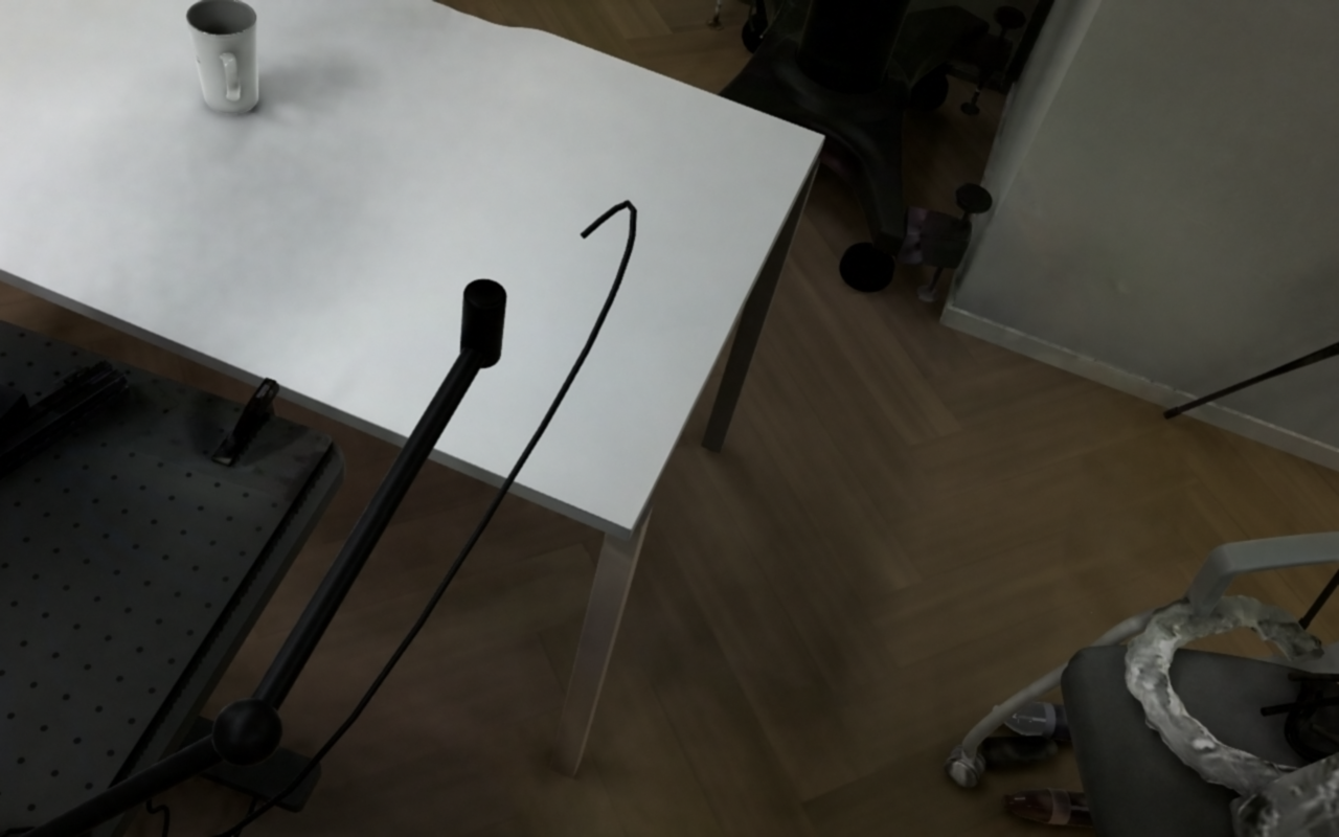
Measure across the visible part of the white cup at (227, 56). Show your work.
Actual size ≈ 7.7 cm
Edges: (194, 57), (257, 56)
Size in pixels = √((257 − 194)² + (57 − 56)²) = 63 px
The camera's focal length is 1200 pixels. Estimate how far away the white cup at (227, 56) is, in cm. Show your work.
Depth = focal length × actual size ÷ size in pixels = 1200 × 7.7 ÷ 63 = 146.7 cm
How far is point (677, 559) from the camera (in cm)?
215.8
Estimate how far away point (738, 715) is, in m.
1.985
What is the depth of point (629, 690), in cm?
198.1
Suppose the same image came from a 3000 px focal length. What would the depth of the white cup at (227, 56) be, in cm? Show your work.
Depth = focal length × actual size ÷ size in pixels = 3000 × 7.7 ÷ 63 = 366.7 cm
